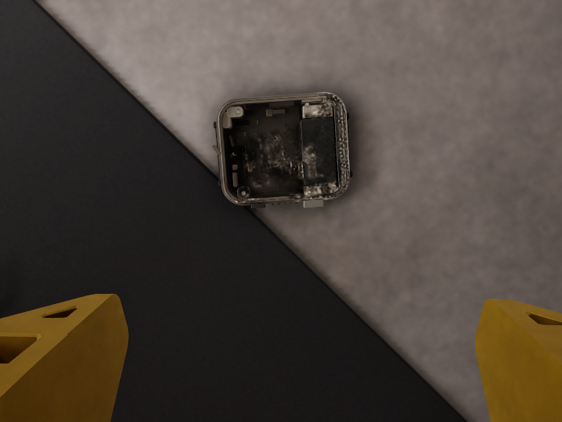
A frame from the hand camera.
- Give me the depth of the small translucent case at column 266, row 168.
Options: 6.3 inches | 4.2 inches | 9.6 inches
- 6.3 inches
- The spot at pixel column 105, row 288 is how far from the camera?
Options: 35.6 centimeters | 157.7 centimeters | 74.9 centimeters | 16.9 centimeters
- 16.9 centimeters
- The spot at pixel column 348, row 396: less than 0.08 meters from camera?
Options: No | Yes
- No
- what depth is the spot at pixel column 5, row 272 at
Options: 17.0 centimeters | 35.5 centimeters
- 17.0 centimeters
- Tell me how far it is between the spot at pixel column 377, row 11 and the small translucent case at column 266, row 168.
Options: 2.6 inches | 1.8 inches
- 2.6 inches
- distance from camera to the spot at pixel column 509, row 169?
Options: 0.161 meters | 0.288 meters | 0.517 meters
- 0.161 meters
